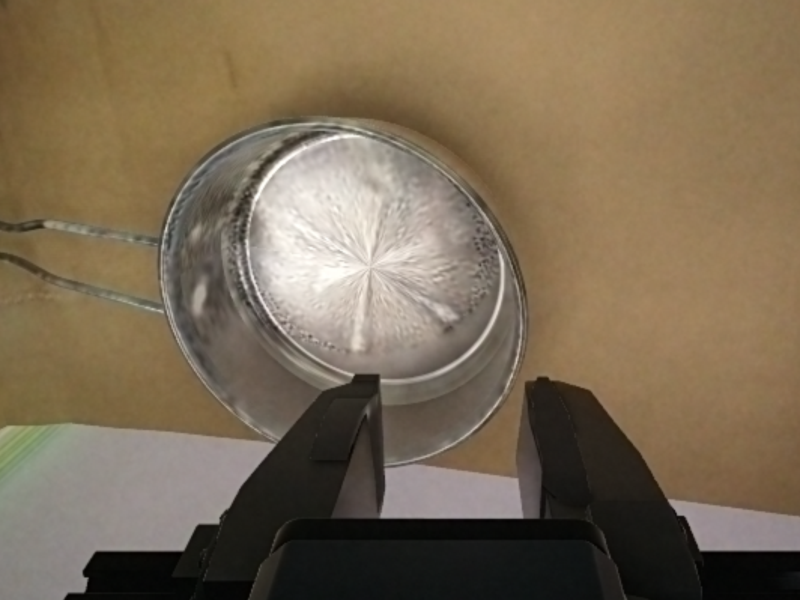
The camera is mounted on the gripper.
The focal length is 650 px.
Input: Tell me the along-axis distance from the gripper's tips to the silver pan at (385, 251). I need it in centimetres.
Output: Roughly 6.6 cm ahead of the tips.
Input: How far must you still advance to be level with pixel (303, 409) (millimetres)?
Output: Around 55 mm forward.
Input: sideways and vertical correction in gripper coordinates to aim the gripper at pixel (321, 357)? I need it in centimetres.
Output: The sideways and vertical offset from the gripper's axis to pixel (321, 357) is 4.1 cm left and 2.7 cm down.
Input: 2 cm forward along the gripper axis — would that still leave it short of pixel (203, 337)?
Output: yes
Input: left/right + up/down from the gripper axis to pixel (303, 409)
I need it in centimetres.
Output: Move the gripper 4.4 cm left and 3.6 cm down.
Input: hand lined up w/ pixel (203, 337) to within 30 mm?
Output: no
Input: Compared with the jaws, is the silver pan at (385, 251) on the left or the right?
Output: That's left.
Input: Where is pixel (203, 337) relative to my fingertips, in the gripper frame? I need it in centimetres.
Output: The TCP reaches pixel (203, 337) after a tool-frame translation of 6.9 cm left, 1.1 cm down and 5.3 cm forward.
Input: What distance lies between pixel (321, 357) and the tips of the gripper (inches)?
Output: It measures 3.4 in.
